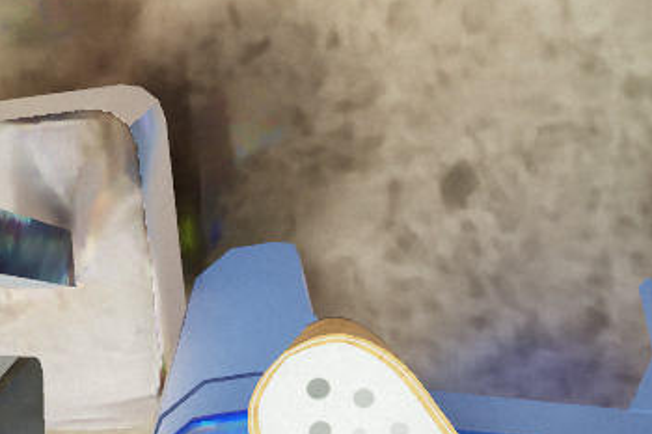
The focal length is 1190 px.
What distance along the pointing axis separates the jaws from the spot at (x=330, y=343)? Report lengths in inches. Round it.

The forward offset of the spot at (x=330, y=343) from the gripper's fingertips along the tool axis is 9 in.

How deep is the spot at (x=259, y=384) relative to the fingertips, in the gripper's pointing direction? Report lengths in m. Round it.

In the pointing direction, the distance still to close between the jaws and the spot at (x=259, y=384) is 0.22 m.

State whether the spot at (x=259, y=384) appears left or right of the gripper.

To grasp the spot at (x=259, y=384), the jaws have to slide left.

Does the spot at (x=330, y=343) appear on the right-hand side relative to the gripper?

No.

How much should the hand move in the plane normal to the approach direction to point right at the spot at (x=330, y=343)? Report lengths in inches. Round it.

To center the spot at (x=330, y=343) on the tool axis, the gripper moves 1 in left and 3 in down.

